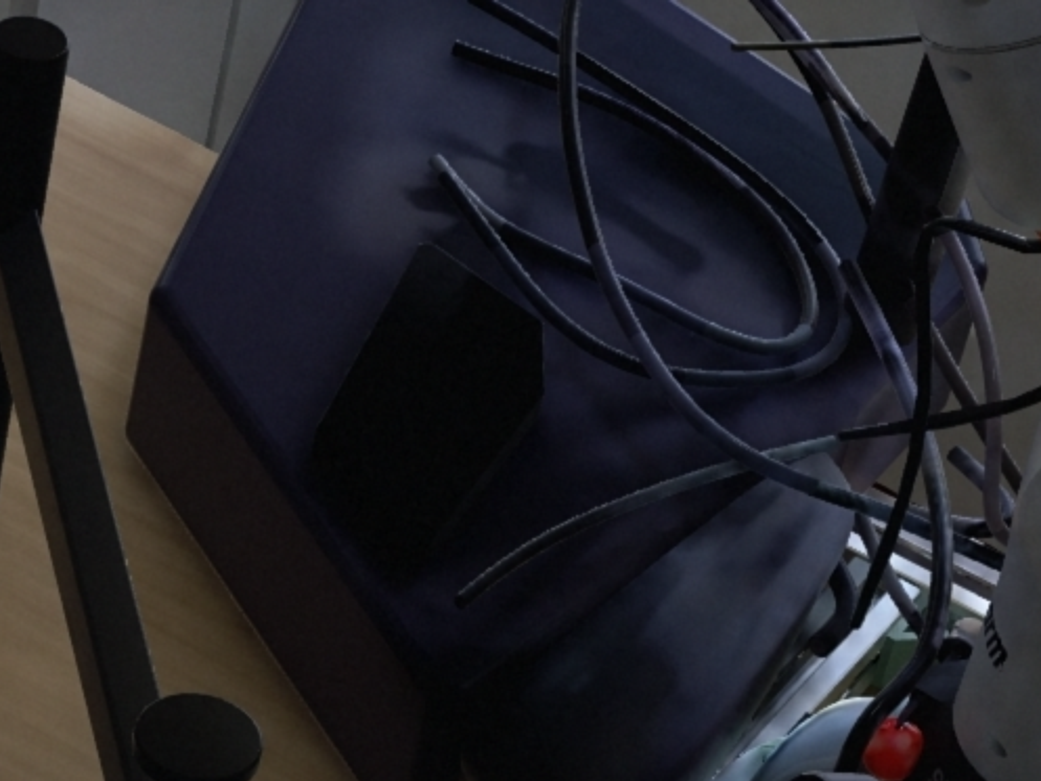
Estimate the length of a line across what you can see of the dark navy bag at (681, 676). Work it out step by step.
Physical size ≈ 8.8 cm
Opposite edges: (606, 601), (741, 735)
Size in pixels = √((741 - 606)² + (735 - 601)²) = 190 px
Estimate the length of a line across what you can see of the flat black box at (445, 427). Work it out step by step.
Physical size ≈ 8.7 cm
Opposite edges: (354, 362), (500, 466)
Size in pixels = √((500 - 354)² + (466 - 362)²) = 179 px
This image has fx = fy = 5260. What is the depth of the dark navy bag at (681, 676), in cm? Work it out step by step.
Distance = focal length · physical size / size in pixels = 5260 · 8.8 / 190 = 243.6 cm
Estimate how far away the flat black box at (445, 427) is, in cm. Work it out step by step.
Distance = focal length · physical size / size in pixels = 5260 · 8.7 / 179 = 255.7 cm
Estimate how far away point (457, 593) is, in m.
2.38
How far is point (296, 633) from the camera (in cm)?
244.2
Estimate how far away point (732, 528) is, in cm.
245.9
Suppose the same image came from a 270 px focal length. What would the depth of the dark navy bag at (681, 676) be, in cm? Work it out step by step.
Distance = focal length · physical size / size in pixels = 270 · 8.8 / 190 = 12.5 cm
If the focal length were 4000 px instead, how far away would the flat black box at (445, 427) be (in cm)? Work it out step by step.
Distance = focal length · physical size / size in pixels = 4000 · 8.7 / 179 = 194.4 cm
